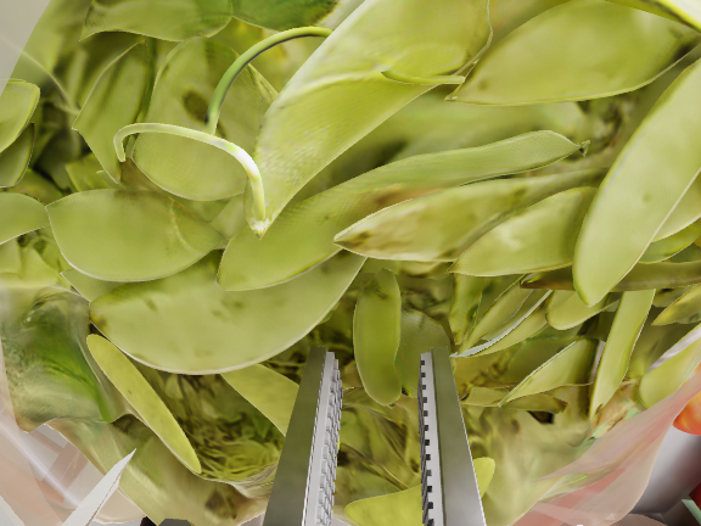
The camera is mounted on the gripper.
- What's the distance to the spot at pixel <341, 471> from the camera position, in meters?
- About 0.193 meters
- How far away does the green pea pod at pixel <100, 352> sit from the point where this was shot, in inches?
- About 6.7 inches
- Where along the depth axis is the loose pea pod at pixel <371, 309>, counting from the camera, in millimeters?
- About 109 millimeters
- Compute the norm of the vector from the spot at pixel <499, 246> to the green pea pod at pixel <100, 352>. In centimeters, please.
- About 18.5 centimeters
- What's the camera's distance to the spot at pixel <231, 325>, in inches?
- About 3.8 inches
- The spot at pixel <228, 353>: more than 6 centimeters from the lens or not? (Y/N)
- Y
